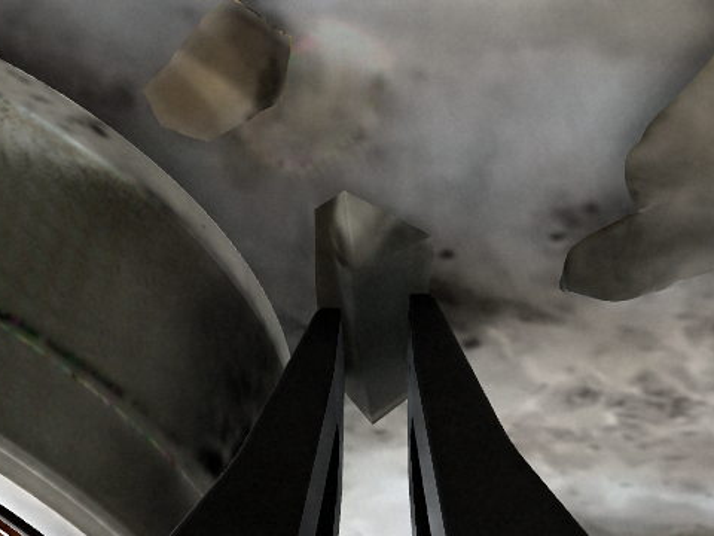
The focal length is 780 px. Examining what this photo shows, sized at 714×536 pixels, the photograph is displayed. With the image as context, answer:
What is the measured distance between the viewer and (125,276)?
82 millimetres

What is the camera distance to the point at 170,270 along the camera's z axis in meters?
0.087

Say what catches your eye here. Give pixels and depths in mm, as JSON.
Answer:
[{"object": "tan scrap", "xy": [231, 88], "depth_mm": 87}]

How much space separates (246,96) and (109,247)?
22 mm

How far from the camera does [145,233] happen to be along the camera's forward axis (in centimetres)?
8.6

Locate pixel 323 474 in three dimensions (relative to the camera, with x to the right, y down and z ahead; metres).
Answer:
(-0.004, 0.022, 0.083)

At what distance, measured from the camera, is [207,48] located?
84 mm

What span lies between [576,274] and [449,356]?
0.018 meters

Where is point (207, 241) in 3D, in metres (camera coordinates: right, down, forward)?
(-0.018, -0.003, 0.094)

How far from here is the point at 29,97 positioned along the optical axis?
0.085 m

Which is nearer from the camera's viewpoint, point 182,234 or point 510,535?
point 510,535

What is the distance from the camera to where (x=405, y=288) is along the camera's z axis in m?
0.101

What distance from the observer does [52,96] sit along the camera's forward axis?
8.8 centimetres

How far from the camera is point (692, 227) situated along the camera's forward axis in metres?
0.078

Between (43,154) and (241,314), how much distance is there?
0.095 ft

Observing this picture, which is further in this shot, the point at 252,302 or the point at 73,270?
the point at 252,302

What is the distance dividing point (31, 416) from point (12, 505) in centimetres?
1.0
